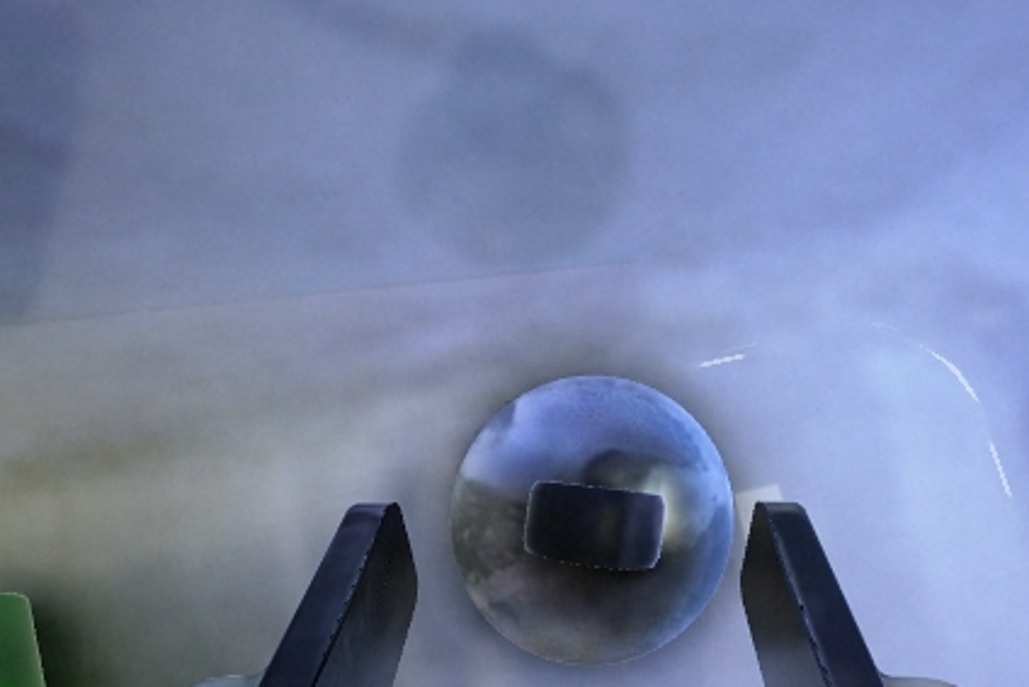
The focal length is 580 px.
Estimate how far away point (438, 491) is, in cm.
17.2
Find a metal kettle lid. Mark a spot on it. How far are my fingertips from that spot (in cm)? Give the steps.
Where the fingertips would meet: at (577, 528), depth ≈ 9.7 cm
Metal kettle lid: at (556, 503), depth ≈ 12.3 cm
Ahead = object depth - fingertip depth = 12.3 - 9.7 = 2.6 cm
Right of the fingertips ≈ -0.5 cm
Down from the fingertips ≈ 0.1 cm
Distance = √(ahead² + right² + down²) = √(2.6² + (-0.5)² + 0.1²) = 2.6 cm
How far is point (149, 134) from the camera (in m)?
0.078
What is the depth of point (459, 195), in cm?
10.5
